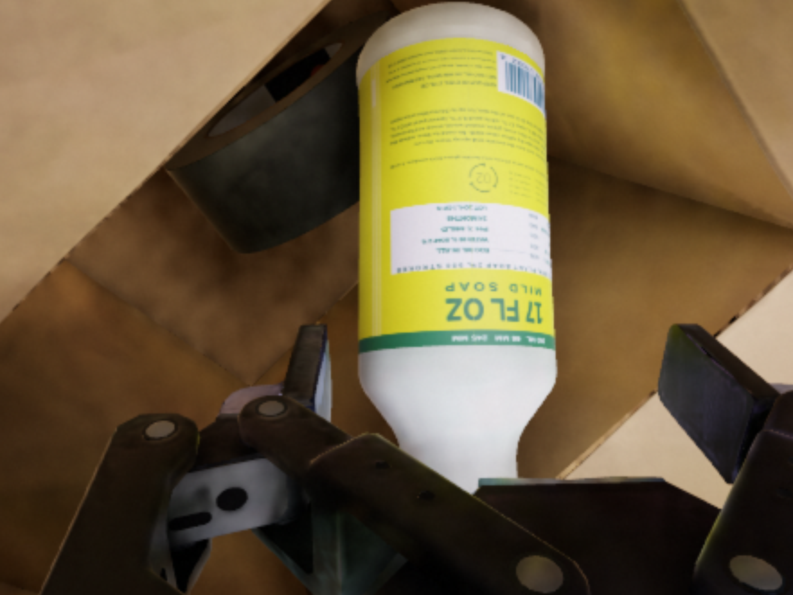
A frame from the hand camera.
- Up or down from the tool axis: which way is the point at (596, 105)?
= up
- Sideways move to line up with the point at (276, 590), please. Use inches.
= left 2.9
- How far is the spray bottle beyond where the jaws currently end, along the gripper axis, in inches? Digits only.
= 0.9
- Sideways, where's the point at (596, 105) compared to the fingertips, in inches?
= right 2.3
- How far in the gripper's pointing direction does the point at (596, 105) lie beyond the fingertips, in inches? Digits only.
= 4.2
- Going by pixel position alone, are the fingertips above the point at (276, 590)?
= yes
